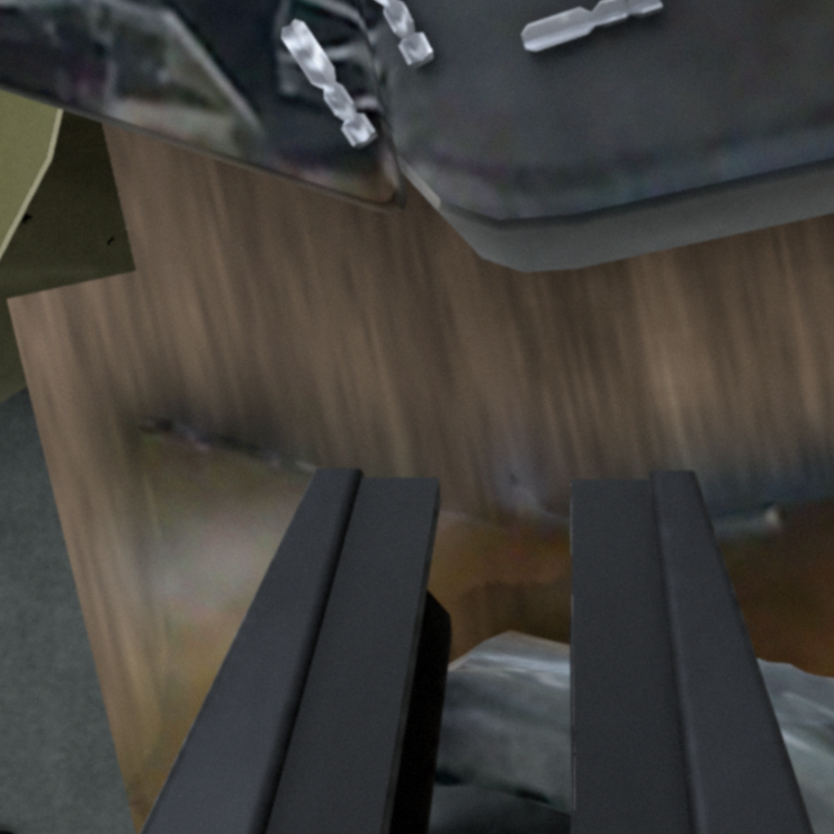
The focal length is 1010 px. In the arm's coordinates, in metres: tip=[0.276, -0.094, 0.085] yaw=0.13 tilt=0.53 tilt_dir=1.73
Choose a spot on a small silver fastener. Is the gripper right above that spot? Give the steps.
Small silver fastener: at (322, 78)
Going straight down, the gripper lands at: (540, 479)
Error right in the image ~ -0.023 m
Error up in the image ~ 0.055 m
Image right, in the arm's axes = (cos(yaw), sin(yaw)) = (cos(0.13), sin(0.13)) = (0.992, 0.130)
Image up, in the arm's axes = (-sin(yaw), cos(yaw)) = (-0.130, 0.992)
Move = error right * image right + error up * image up = -0.023 * (0.992, 0.130) + 0.055 * (-0.130, 0.992) = (-0.030, 0.052) m
Target = tip + move = (0.276, -0.094) + (-0.030, 0.052) = (0.246, -0.042) m
Distance to move = sqrt((-0.030)**2 + 0.052**2) = 0.060 m
Lined up (within 0.02 m)? 0.060 >= 0.02, so no
